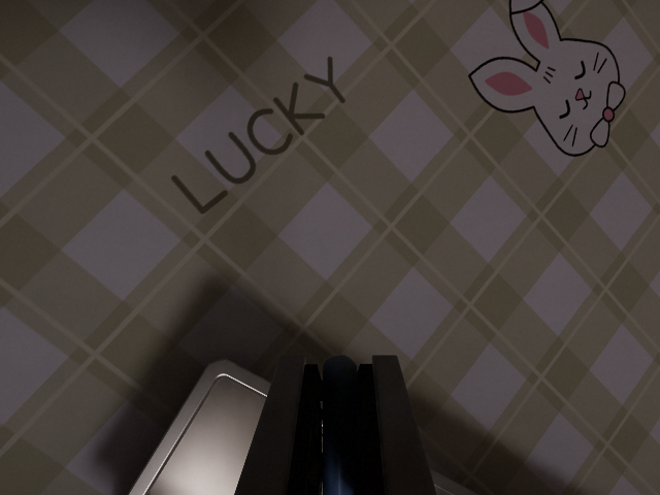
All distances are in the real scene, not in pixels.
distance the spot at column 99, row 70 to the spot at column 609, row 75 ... 0.27 metres
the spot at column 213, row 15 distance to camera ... 0.22 metres
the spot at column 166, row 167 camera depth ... 0.22 metres
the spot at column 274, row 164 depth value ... 0.23 metres
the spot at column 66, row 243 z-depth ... 0.21 metres
